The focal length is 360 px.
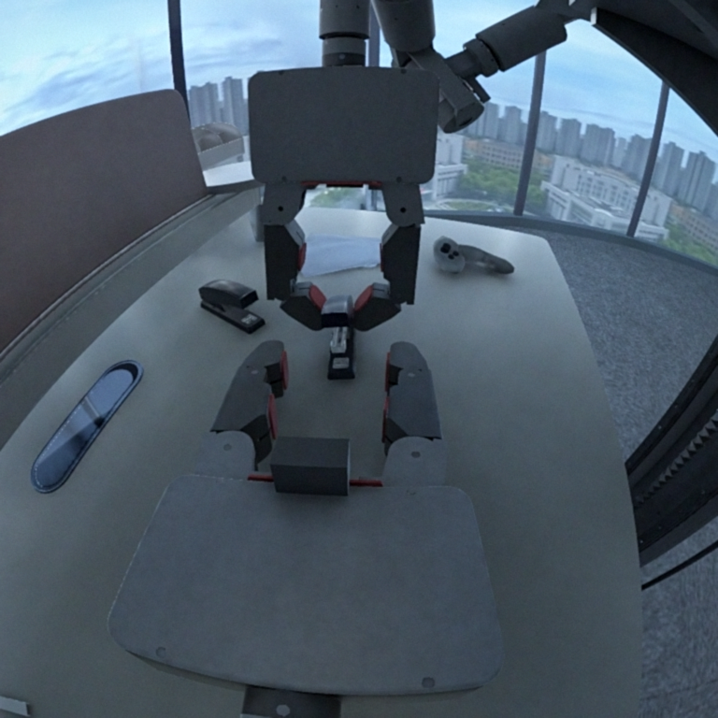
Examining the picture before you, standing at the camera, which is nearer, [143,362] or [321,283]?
[143,362]

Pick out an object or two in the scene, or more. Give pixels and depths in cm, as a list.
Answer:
- dark stapler [337, 306]: 37.5 cm
- grey game controller [459, 254]: 59.2 cm

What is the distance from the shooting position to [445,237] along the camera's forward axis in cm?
61.4

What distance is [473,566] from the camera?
14.7 cm

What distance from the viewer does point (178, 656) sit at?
0.101m

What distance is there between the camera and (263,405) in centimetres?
26.3

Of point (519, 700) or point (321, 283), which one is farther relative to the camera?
point (321, 283)

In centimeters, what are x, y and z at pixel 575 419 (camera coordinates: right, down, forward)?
(24.3, 6.8, 35.5)

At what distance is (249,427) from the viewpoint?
0.806ft

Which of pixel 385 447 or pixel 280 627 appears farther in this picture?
pixel 385 447

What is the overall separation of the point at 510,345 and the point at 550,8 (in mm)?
399

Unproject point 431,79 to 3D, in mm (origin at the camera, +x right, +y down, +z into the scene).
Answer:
(64, -248, 253)

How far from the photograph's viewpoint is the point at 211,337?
46.1 cm

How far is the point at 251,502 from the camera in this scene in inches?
7.14

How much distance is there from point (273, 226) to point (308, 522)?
286mm

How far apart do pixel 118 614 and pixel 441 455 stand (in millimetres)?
202

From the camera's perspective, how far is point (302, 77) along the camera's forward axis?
25.5 cm

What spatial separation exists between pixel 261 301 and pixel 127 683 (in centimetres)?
49.6
